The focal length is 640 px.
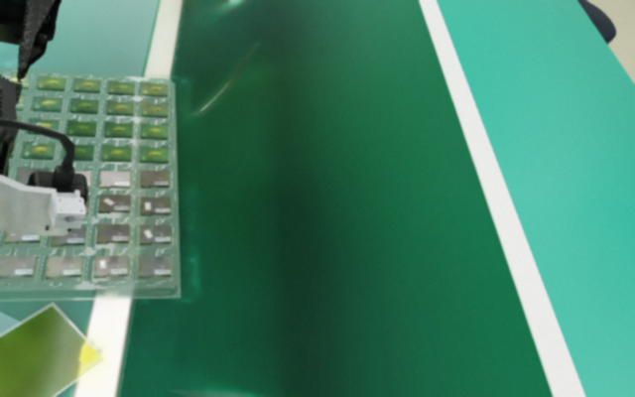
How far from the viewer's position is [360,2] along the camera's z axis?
1.09m

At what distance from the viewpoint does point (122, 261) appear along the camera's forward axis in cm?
60.5

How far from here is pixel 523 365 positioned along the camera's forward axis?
24.82 inches

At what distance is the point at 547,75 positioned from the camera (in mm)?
1035

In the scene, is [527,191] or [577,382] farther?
[527,191]

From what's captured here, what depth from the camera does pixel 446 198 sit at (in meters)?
0.78

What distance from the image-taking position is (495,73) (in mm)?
1006

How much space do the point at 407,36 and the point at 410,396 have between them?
0.64 meters

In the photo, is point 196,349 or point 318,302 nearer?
point 196,349

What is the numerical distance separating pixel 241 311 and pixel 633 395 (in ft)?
1.28

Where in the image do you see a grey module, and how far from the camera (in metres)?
(20, 265), 0.580 metres

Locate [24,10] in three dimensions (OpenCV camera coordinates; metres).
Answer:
(-0.262, -0.168, 0.576)

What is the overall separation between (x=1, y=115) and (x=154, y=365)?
0.24 meters

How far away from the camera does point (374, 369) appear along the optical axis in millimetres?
594

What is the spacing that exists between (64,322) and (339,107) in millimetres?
458

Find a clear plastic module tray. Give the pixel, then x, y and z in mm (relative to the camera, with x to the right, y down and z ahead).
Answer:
[91, 249], at (-214, 48, 609)

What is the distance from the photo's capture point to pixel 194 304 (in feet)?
1.98

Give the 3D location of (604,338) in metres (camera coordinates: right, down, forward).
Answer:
(0.300, 0.146, 0.672)

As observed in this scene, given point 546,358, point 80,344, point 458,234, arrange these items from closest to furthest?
point 80,344, point 546,358, point 458,234
